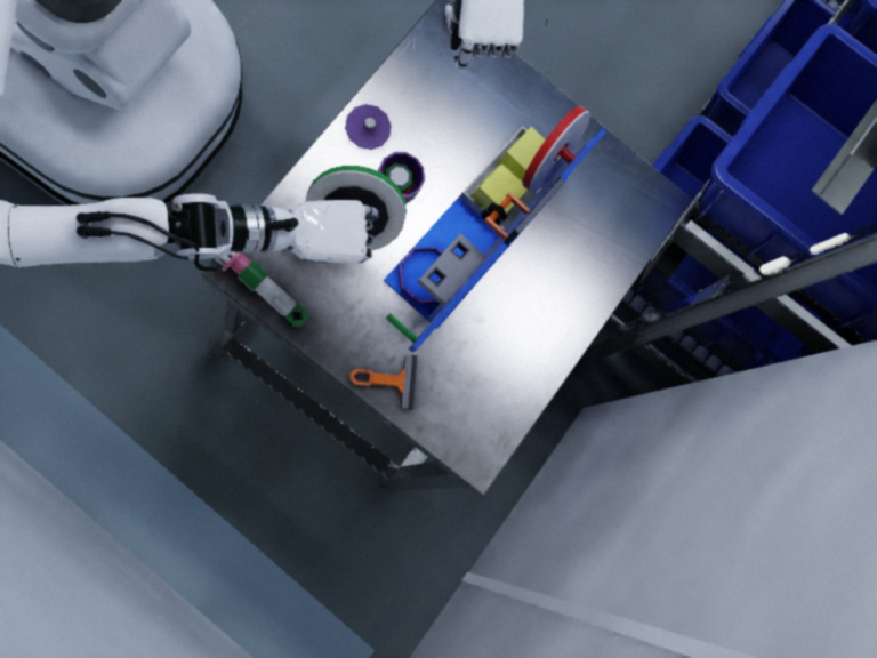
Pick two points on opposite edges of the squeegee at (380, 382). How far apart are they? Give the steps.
True size ≈ 9.5 cm
Endpoints: (351, 382), (415, 382)
Size in the image = 415 − 351 = 64 px
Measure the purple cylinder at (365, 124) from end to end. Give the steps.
True size ≈ 7.1 cm
Endpoints: (351, 110), (384, 143)
Size in the image = √((384 − 351)² + (143 − 110)²) = 47 px
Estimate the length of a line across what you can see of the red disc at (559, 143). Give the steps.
True size ≈ 13.8 cm
Endpoints: (528, 189), (584, 108)
Size in the image = √((584 − 528)² + (189 − 108)²) = 98 px
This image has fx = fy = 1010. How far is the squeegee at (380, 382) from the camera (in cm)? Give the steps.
Distance = focal length × true size / size in the image = 1010 × 9.5 / 64 = 149.9 cm
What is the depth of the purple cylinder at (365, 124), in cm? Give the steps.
Distance = focal length × true size / size in the image = 1010 × 7.1 / 47 = 152.6 cm
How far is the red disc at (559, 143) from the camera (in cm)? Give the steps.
Distance = focal length × true size / size in the image = 1010 × 13.8 / 98 = 142.2 cm
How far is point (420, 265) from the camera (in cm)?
154.2
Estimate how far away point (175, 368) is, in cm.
217.0
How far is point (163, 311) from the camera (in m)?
2.184
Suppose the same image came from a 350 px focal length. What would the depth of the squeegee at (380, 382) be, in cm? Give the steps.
Distance = focal length × true size / size in the image = 350 × 9.5 / 64 = 52.0 cm
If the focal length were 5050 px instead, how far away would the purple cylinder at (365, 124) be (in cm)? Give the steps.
Distance = focal length × true size / size in the image = 5050 × 7.1 / 47 = 762.9 cm
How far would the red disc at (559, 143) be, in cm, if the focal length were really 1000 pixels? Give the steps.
Distance = focal length × true size / size in the image = 1000 × 13.8 / 98 = 140.8 cm
